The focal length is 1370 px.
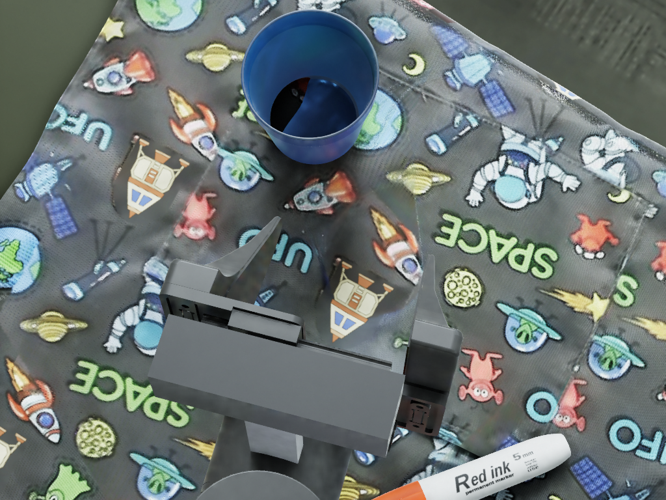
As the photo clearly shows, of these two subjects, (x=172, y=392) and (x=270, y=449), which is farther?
(x=270, y=449)

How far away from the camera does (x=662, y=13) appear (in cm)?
163.2

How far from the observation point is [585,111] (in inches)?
32.30

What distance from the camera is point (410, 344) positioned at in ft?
1.82

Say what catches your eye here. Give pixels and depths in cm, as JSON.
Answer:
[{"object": "blue cup", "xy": [326, 58], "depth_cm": 79.9}]

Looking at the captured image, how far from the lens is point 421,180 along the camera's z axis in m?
0.81

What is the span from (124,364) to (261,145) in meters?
0.15

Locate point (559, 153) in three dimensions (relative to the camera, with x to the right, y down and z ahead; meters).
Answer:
(0.134, -0.057, 0.813)

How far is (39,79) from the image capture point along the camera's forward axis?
832 mm

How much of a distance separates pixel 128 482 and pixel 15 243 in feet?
0.50

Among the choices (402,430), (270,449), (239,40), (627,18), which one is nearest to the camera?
(270,449)

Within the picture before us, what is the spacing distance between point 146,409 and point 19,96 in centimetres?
20.7

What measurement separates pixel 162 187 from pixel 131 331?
0.09 metres

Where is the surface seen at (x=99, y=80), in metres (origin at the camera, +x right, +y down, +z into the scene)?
(-0.141, -0.102, 0.828)

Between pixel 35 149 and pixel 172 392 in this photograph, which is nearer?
pixel 172 392

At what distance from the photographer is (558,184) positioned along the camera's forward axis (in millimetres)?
808

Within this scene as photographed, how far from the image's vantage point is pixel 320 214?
0.80 m

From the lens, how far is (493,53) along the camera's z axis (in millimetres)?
830
